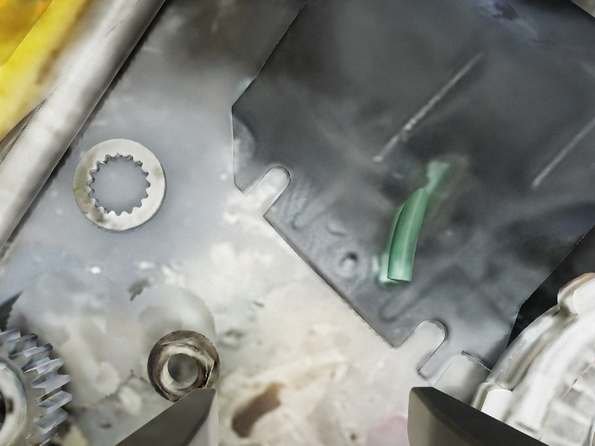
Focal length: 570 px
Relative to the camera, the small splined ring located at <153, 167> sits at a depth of 17.1 centimetres.
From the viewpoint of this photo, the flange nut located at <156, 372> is 16.1 centimetres away.
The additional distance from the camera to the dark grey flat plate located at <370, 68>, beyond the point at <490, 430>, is 8.7 centimetres.
